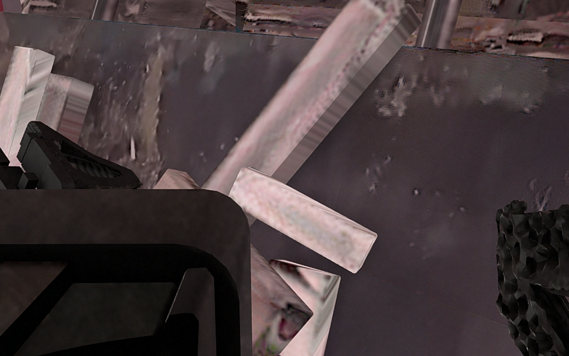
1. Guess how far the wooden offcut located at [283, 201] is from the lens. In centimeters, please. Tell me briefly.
It's about 40.9cm away.
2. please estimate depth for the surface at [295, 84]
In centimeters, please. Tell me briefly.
Somewhere near 43.9cm.
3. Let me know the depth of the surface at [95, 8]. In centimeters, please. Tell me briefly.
I'd say 70.8cm.
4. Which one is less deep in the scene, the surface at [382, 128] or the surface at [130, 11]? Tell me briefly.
The surface at [382, 128] is nearer the lens.
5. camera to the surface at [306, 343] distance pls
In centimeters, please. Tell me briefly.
Estimated at 40.4cm.
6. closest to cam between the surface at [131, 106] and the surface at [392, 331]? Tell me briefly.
The surface at [392, 331] is nearer the lens.
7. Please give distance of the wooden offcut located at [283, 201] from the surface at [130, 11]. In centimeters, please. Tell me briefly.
About 54.8cm apart.
